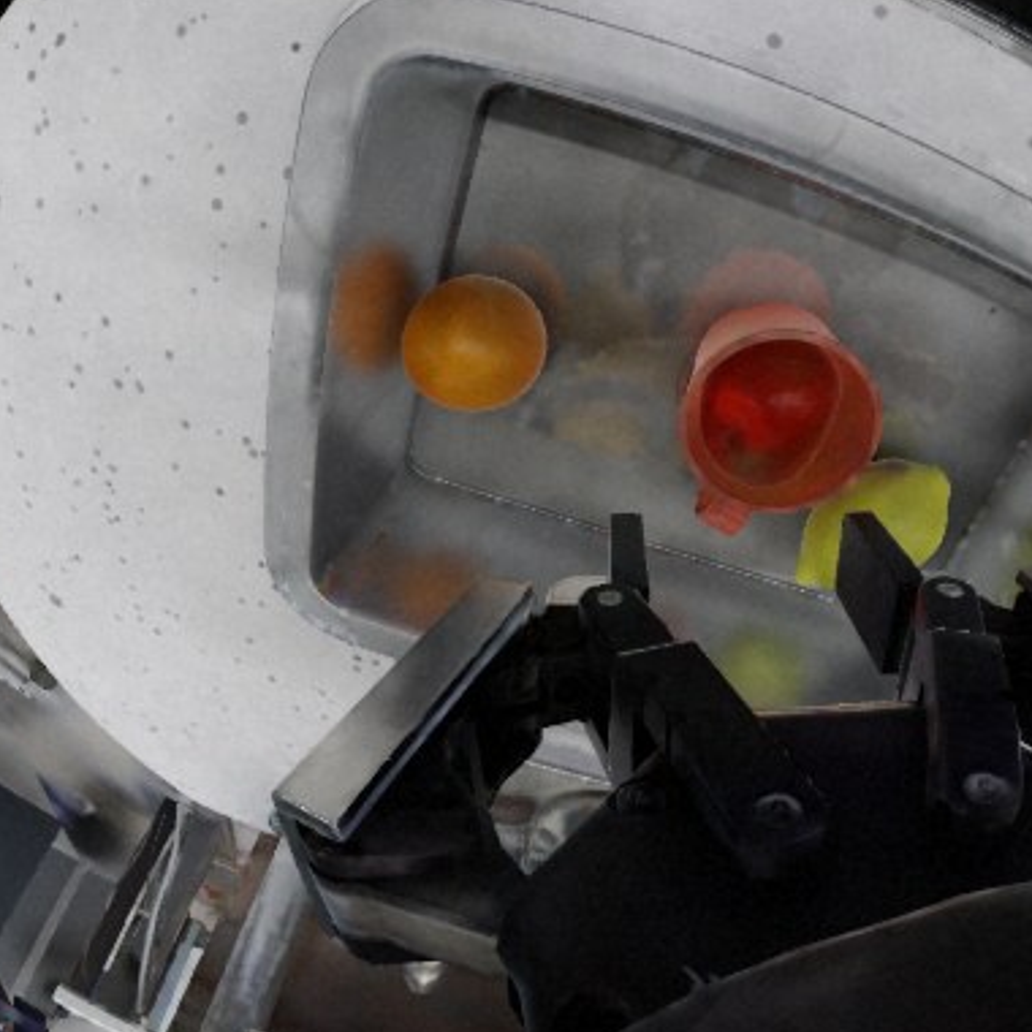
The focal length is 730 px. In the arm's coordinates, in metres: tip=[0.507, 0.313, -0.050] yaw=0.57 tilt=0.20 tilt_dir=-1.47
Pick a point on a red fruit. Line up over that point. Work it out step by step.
Red fruit: pixel (783, 408)
Going straight down, the gripper lands at: (734, 467)
Error right in the picture ≈ 0.010 m
Error up in the picture ≈ 0.022 m
Picture right, in the arm's axes = (cos(yaw), sin(yaw)) = (cos(0.57), sin(0.57)) = (0.842, 0.540)
Picture up, in the arm's axes = (-sin(yaw), cos(yaw)) = (-0.540, 0.842)
Move = error right × picture right + error up × picture up = 0.010 × (0.842, 0.540) + 0.022 × (-0.540, 0.842) = (-0.003, 0.024) m
Goal = tip + move = (0.507, 0.313) + (-0.003, 0.024) = (0.504, 0.337) m
Distance to move = √((-0.003)² + 0.024²) = 0.024 m
Lined up before moving (within 0.02 m)? 0.024 ≥ 0.02, so no
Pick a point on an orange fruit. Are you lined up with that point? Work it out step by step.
Orange fruit: pixel (471, 321)
Going straight down, the gripper lands at: (734, 467)
Error right in the picture ≈ -0.073 m
Error up in the picture ≈ 0.036 m
Picture right, in the arm's axes = (cos(yaw), sin(yaw)) = (cos(0.57), sin(0.57)) = (0.842, 0.540)
Picture up, in the arm's axes = (-sin(yaw), cos(yaw)) = (-0.540, 0.842)
Move = error right × picture right + error up × picture up = -0.073 × (0.842, 0.540) + 0.036 × (-0.540, 0.842) = (-0.081, -0.009) m
Goal = tip + move = (0.507, 0.313) + (-0.081, -0.009) = (0.426, 0.304) m
Distance to move = √((-0.081)² + (-0.009)²) = 0.081 m
Lined up (within 0.02 m)? 0.081 ≥ 0.02, so no
